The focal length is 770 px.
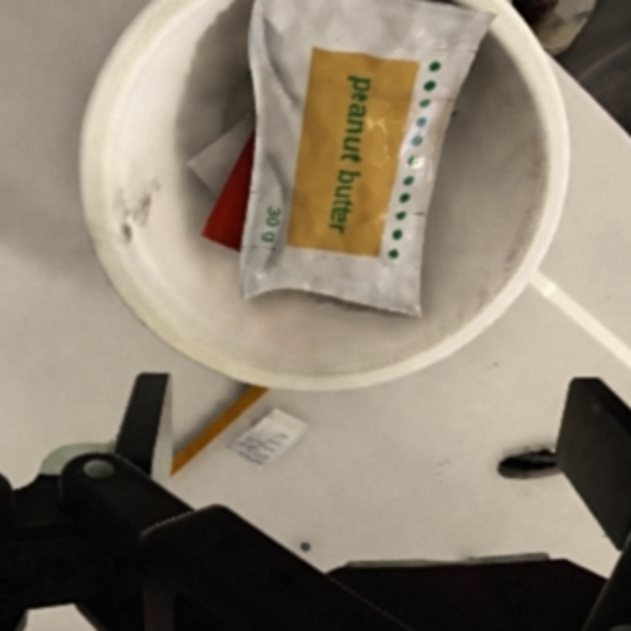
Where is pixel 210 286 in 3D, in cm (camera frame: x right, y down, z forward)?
(-3.7, -1.0, 27.1)

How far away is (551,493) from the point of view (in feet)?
1.343

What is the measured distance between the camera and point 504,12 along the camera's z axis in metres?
0.207

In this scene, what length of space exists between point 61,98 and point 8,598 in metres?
0.216

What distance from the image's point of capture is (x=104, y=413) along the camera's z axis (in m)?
0.352

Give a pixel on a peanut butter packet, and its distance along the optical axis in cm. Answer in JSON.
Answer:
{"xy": [340, 61], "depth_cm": 21.7}

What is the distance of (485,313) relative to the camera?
10.27 inches

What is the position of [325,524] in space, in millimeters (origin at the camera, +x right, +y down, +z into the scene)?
(6, 112, 404)

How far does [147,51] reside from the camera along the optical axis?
0.672ft

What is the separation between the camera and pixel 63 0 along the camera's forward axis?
253 millimetres

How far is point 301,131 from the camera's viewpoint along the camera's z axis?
0.235m

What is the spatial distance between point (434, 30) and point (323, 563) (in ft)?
1.011

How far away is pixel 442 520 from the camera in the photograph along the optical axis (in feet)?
1.348
